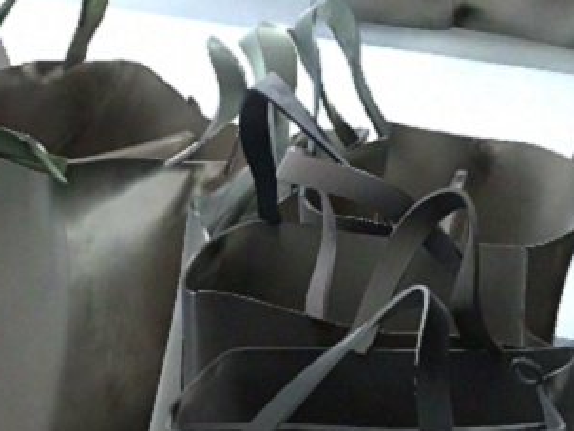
### How far is the surface at [232, 128] from me, looking through this camera (feet)? Leave out the unit.
8.8

### I need to know: is the surface at [97, 194] over 4 feet from the camera? (yes/no)
Yes.

### How much distance separates the camera from the tote at [61, 192] (feet)? Leave out the unit.
8.2

### Compute the depth of the surface at [198, 27] in camera coordinates. Use feet. Leave out the unit.
11.6

### Taking 18 feet as the threshold, is the surface at [154, 179] beyond it from the camera? (yes/no)
No.

### What's the depth of the surface at [348, 331] in this frame (feet)? Leave out the unit.
7.3

